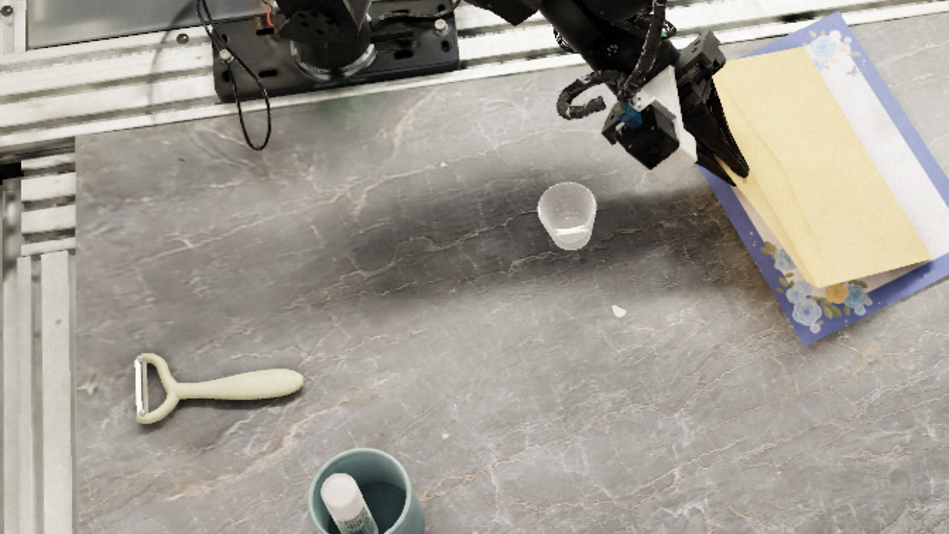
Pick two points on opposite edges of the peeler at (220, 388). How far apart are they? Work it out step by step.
Physical size ≈ 12.4 cm
Endpoints: (135, 388), (297, 388)
Size in the image = 297 - 135 = 162 px
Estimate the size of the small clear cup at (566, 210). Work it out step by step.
Physical size ≈ 5.4 cm
Endpoints: (566, 182), (566, 249)
Size in the image = 249 - 182 = 67 px
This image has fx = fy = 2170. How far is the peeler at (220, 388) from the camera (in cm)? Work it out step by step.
Distance = focal length · physical size / size in the image = 2170 · 12.4 / 162 = 166.1 cm
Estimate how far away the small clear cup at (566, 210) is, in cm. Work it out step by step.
Distance = focal length · physical size / size in the image = 2170 · 5.4 / 67 = 174.9 cm
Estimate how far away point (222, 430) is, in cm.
165.1
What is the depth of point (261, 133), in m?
1.775
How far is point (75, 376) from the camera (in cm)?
170.4
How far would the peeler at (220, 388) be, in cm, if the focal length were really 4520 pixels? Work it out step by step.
Distance = focal length · physical size / size in the image = 4520 · 12.4 / 162 = 346.0 cm
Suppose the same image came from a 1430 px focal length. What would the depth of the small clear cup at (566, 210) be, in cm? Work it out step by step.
Distance = focal length · physical size / size in the image = 1430 · 5.4 / 67 = 115.3 cm
